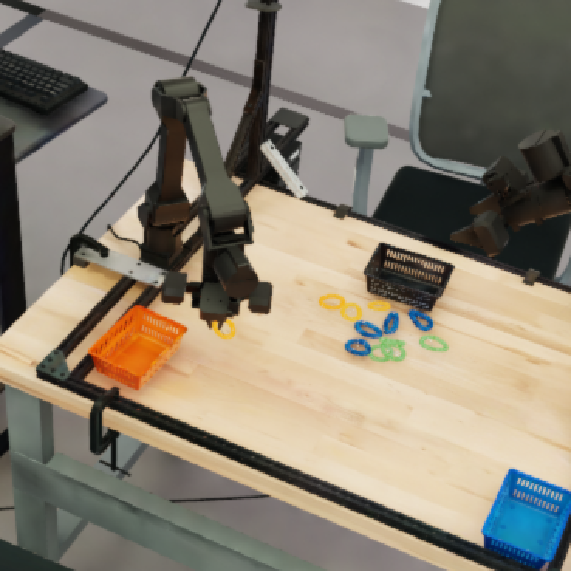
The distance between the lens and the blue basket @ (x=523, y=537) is 1.91 metres.
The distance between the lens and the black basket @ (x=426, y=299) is 2.29 metres.
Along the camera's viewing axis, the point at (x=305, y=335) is 2.24 metres out.
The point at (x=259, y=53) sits 2.39 metres from the camera.
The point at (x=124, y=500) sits 2.23 metres from the camera.
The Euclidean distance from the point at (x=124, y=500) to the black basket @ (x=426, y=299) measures 0.69 metres.
